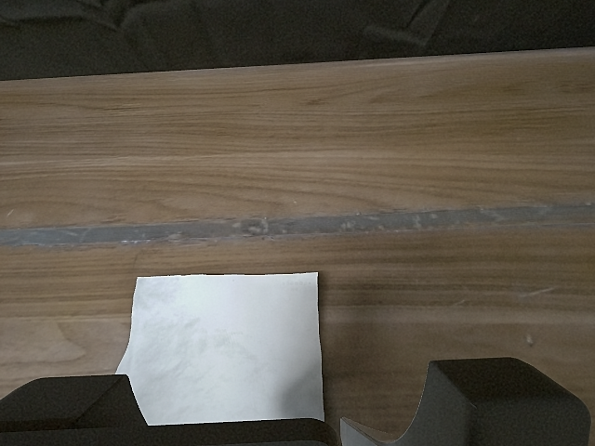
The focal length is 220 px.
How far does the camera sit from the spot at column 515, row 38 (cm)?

About 31.5 cm

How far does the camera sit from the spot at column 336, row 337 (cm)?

About 16.8 cm

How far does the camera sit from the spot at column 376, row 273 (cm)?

About 18.6 cm

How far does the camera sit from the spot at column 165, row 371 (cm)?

About 15.9 cm

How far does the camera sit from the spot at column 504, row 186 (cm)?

About 21.6 cm

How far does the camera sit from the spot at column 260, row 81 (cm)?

About 30.6 cm

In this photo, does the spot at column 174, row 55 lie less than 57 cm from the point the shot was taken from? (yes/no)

Yes

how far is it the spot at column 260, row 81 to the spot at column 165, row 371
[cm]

About 34.5 cm

